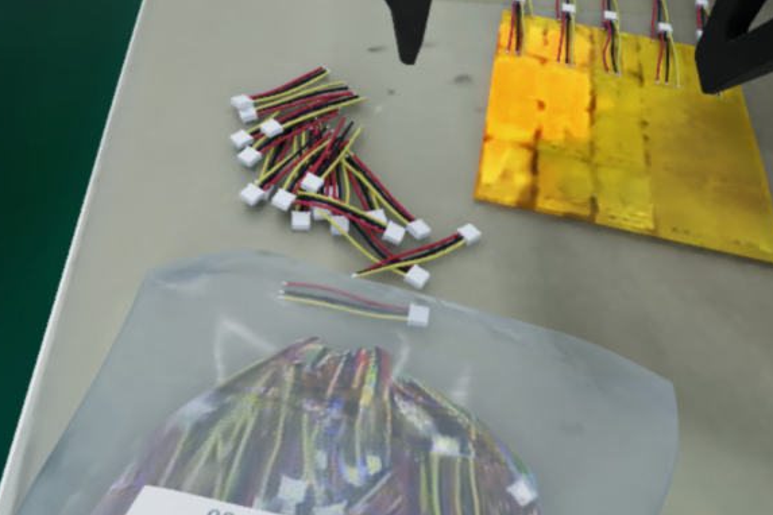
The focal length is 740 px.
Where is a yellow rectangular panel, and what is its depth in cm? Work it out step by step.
Pixel: (629, 95)
Endpoints: (492, 78), (753, 134)
Apparent size = sqrt((753 - 492)^2 + (134 - 78)^2) = 267 px
Actual size: about 11.8 cm
Distance from the camera = focal length * actual size / apparent size = 740 * 11.8 / 267 = 32.7 cm
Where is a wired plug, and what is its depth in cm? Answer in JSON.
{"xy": [247, 154], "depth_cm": 28.1}
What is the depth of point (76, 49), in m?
0.335
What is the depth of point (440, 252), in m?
0.262
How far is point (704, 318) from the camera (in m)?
0.258
